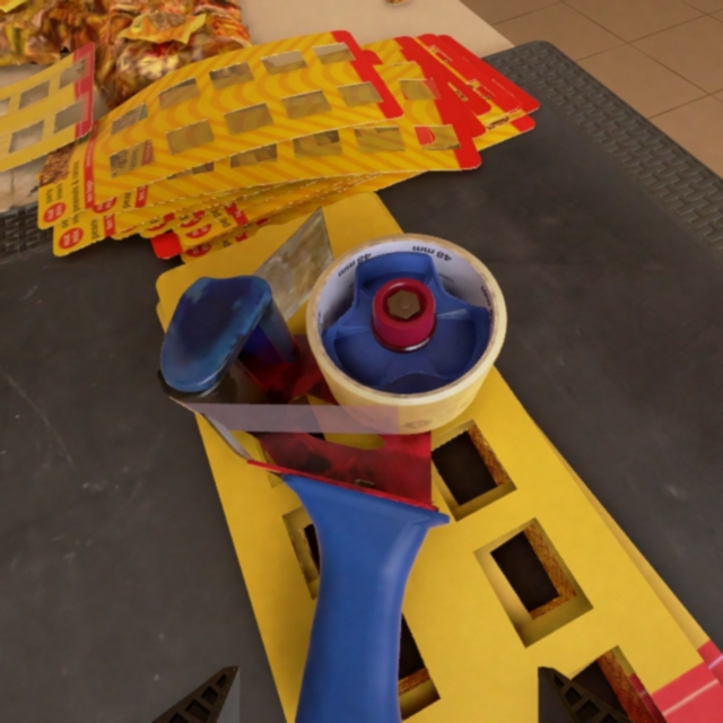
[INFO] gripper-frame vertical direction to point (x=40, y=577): Down.
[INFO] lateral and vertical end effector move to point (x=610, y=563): 10.3 centimeters right and 1.2 centimeters up.
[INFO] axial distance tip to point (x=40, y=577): 8.7 centimeters.
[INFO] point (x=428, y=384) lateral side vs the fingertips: Right.
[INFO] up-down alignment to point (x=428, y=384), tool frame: 9.1 centimeters up.
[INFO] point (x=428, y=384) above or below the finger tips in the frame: Above.
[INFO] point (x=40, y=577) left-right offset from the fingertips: 18.4 centimeters left.
